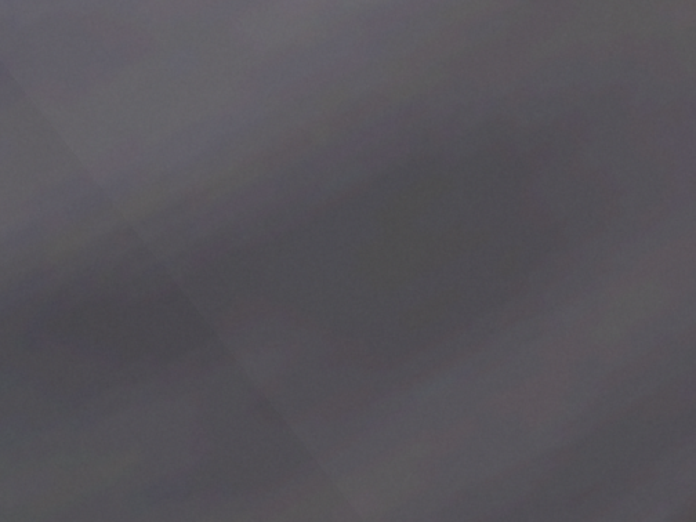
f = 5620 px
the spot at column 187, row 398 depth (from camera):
78.3 cm
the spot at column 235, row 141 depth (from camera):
78.6 cm
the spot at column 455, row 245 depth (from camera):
79.2 cm
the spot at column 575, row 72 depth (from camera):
79.8 cm
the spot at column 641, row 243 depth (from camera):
79.8 cm
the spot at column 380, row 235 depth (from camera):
79.0 cm
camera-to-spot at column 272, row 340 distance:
78.5 cm
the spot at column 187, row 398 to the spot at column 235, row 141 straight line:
3.7 cm
